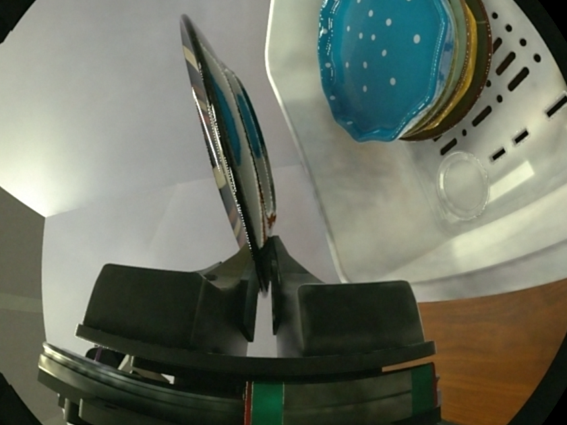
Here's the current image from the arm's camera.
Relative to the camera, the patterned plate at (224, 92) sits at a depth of 8.2 cm.
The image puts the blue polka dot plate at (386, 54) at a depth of 15.9 cm.
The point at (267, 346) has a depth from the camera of 56.2 cm.
